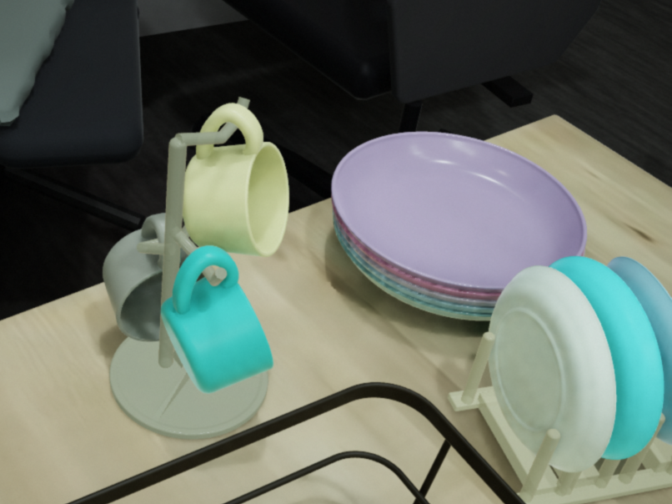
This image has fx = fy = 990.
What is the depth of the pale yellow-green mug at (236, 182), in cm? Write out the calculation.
Real span: about 7.8 cm
Edges: (231, 252), (243, 106)
Span in the image = sqrt((243 - 231)^2 + (252 - 106)^2) = 146 px
Depth = focal length * real span / span in the image = 990 * 7.8 / 146 = 52.9 cm
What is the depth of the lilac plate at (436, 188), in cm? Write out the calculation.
Real span: about 17.5 cm
Edges: (331, 180), (586, 243)
Span in the image = sqrt((586 - 331)^2 + (243 - 180)^2) = 263 px
Depth = focal length * real span / span in the image = 990 * 17.5 / 263 = 65.9 cm
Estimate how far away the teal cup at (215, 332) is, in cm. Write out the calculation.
Real span: about 7.4 cm
Edges: (185, 259), (236, 382)
Span in the image = sqrt((236 - 185)^2 + (382 - 259)^2) = 133 px
Depth = focal length * real span / span in the image = 990 * 7.4 / 133 = 55.1 cm
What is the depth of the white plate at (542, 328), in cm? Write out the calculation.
Real span: about 11.0 cm
Edges: (526, 267), (577, 472)
Span in the image = sqrt((577 - 526)^2 + (472 - 267)^2) = 211 px
Depth = focal length * real span / span in the image = 990 * 11.0 / 211 = 51.6 cm
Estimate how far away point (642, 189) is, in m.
0.794
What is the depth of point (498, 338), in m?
0.554
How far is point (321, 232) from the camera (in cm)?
71.4
